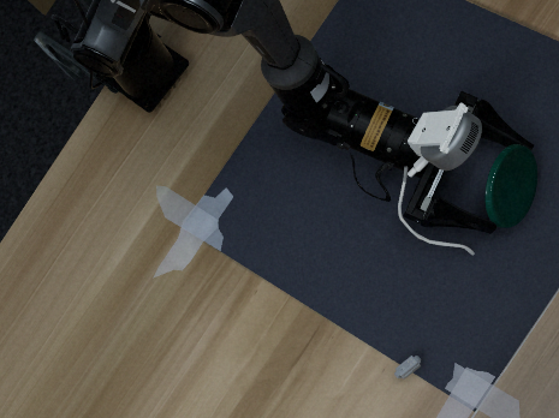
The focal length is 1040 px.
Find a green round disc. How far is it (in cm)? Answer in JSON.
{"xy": [509, 187], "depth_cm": 109.0}
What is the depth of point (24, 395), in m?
1.271
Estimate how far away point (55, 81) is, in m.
2.205
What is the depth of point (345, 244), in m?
1.184
